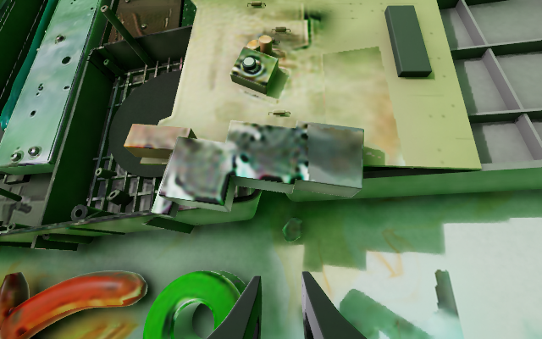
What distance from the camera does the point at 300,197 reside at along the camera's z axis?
13.3 cm

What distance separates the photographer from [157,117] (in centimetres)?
17.9

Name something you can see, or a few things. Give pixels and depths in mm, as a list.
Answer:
- green circuit board [247, 60]: 99 mm
- pliers [68, 297]: 132 mm

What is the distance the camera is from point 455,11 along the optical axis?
17.5 centimetres

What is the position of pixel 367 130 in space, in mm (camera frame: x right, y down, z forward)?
(39, -15, 96)

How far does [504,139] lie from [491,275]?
7.6 cm

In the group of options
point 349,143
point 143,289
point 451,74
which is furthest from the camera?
point 143,289

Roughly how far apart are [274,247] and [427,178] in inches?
3.35

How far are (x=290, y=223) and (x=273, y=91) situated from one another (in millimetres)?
75

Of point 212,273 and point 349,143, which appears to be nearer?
point 349,143

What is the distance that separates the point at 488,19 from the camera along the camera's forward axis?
16.8cm

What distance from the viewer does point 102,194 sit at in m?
0.17

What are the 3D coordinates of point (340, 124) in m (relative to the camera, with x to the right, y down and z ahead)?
(0.028, -0.018, 0.097)

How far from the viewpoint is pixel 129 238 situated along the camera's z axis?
0.514ft

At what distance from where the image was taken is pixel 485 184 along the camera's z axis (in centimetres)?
11.3

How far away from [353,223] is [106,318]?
15.4cm

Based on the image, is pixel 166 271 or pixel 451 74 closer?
pixel 451 74

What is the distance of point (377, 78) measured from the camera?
4.13 inches
